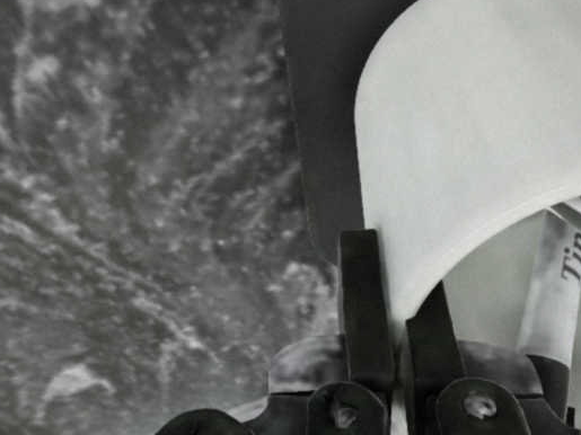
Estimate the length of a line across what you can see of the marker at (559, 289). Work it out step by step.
True span: about 1.0 cm
Edge pixels: (530, 283), (579, 293)
Apparent span = sqrt((579 - 530)^2 + (293 - 283)^2) = 50 px
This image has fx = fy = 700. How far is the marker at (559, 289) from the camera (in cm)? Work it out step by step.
Distance = focal length * true span / apparent span = 700 * 1.0 / 50 = 14.0 cm
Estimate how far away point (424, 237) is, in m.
0.113
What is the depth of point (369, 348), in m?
0.109
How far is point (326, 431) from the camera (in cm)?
9.2
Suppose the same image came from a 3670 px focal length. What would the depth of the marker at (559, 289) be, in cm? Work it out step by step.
Distance = focal length * true span / apparent span = 3670 * 1.0 / 50 = 73.4 cm
